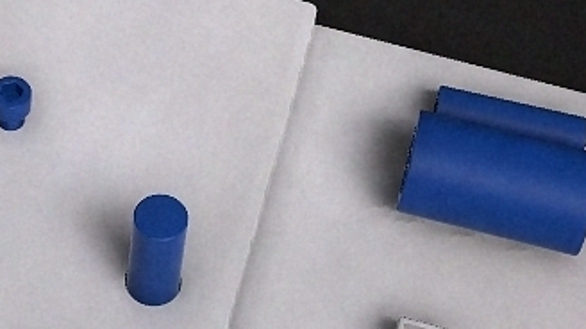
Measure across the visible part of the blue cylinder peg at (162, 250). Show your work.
Physical size ≈ 1.6 cm
Edges: (130, 247), (183, 253)
Size in pixels = √((183 − 130)² + (253 − 247)²) = 53 px
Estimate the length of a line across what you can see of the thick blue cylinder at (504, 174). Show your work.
Physical size ≈ 3.3 cm
Edges: (489, 235), (515, 132)
Size in pixels = √((515 − 489)² + (235 − 132)²) = 106 px
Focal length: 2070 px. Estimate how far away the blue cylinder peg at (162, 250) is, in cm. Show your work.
Distance from the camera = focal length × physical size ÷ size in pixels = 2070 × 1.6 ÷ 53 = 62.5 cm
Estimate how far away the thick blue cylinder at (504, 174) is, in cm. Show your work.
Distance from the camera = focal length × physical size ÷ size in pixels = 2070 × 3.3 ÷ 106 = 64.4 cm
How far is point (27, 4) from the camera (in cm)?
68.6
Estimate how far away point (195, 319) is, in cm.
61.4
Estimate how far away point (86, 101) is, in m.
0.662
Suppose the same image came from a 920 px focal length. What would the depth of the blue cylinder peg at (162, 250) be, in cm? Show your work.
Distance from the camera = focal length × physical size ÷ size in pixels = 920 × 1.6 ÷ 53 = 27.8 cm
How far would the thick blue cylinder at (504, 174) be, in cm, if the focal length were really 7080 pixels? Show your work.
Distance from the camera = focal length × physical size ÷ size in pixels = 7080 × 3.3 ÷ 106 = 220.4 cm
